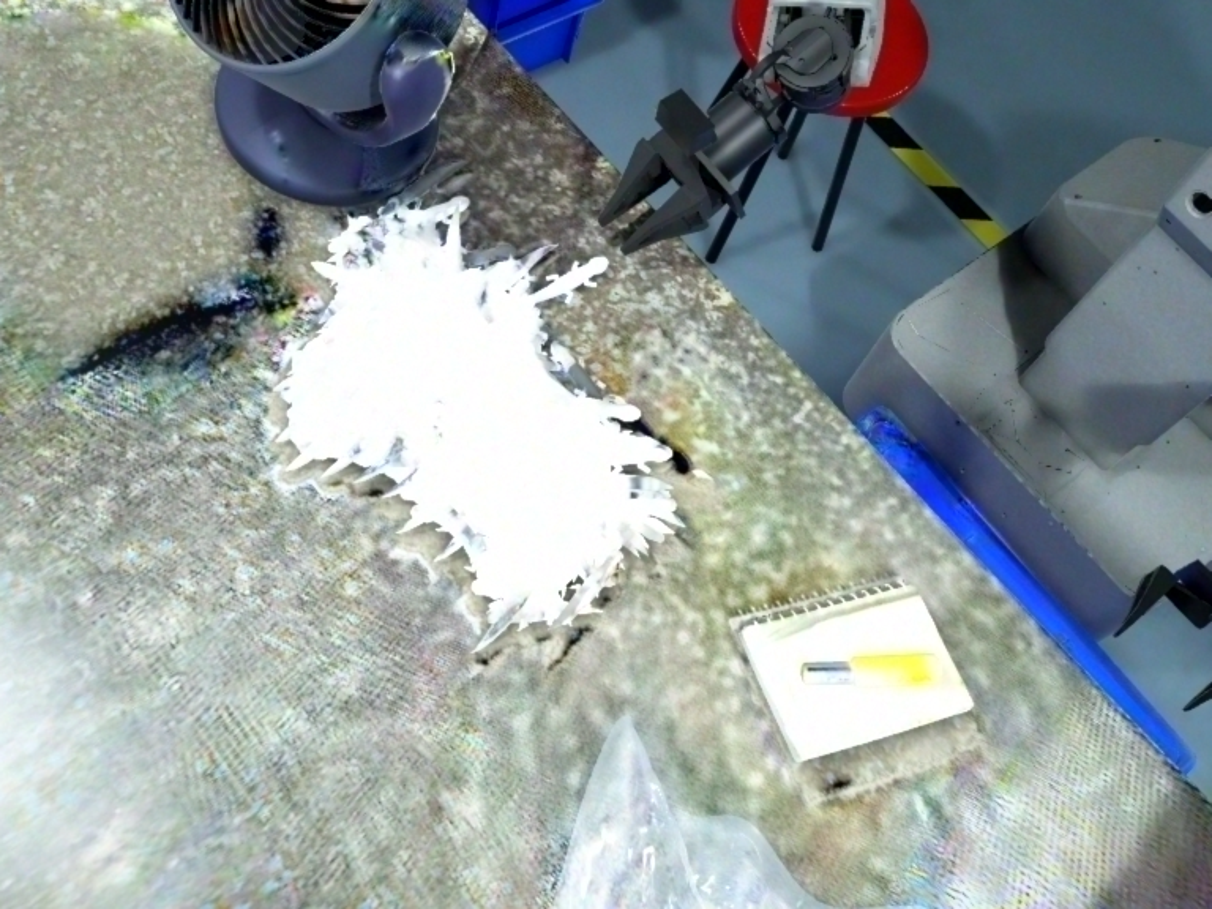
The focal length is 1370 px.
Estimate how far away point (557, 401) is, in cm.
108.0
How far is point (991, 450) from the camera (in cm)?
176.1
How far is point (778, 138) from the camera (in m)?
1.133
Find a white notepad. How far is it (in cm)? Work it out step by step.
Position in the image: (903, 613)
Endpoints: (836, 604), (877, 738)
Apparent span = √((877 − 836)² + (738 − 604)²) = 140 px
True span ≈ 10.5 cm
Distance from the camera = focal length × true span ÷ apparent span = 1370 × 10.5 ÷ 140 = 102.8 cm
